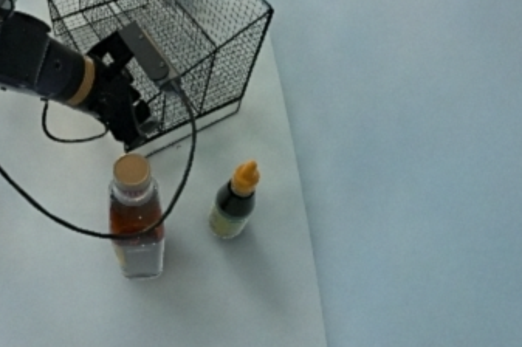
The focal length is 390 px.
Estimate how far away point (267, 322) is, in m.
0.491
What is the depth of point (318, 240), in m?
0.553
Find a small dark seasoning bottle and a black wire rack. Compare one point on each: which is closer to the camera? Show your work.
Small dark seasoning bottle: pixel (233, 208), depth ≈ 47.8 cm
Black wire rack: pixel (205, 127), depth ≈ 66.7 cm
Compare the depths: 47.8 < 66.7
Closer to the camera: small dark seasoning bottle
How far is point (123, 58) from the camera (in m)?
0.385
